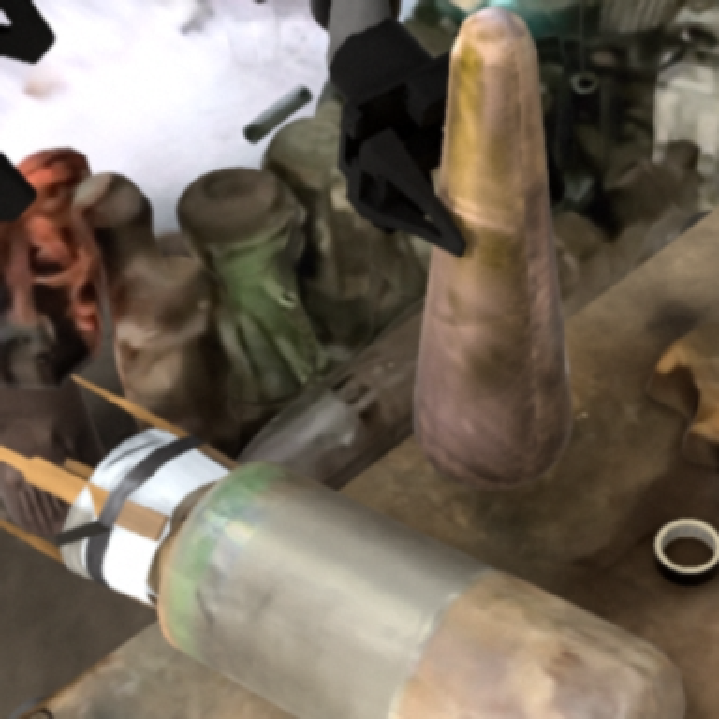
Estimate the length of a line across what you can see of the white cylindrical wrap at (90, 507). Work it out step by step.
Physical span: about 11.8 cm
Opposite edges: (60, 559), (146, 411)
Span in pixels = sqrt((146 - 60)^2 + (559 - 411)^2) = 171 px
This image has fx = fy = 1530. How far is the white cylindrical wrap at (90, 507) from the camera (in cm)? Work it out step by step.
Depth = focal length * physical span / span in pixels = 1530 * 11.8 / 171 = 105.6 cm
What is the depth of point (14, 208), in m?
0.503
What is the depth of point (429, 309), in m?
0.929
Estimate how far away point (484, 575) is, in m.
0.892
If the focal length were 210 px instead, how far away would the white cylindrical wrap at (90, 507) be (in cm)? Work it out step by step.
Depth = focal length * physical span / span in pixels = 210 * 11.8 / 171 = 14.5 cm
